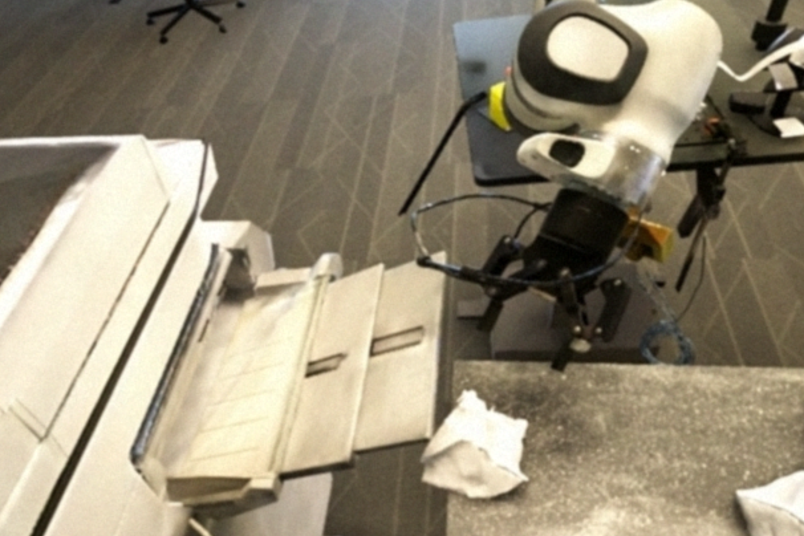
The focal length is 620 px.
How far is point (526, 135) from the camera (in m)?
0.702
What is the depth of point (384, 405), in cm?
69.9
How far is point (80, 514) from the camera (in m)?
0.569
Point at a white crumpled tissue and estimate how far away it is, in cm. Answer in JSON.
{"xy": [462, 465], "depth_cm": 65.5}
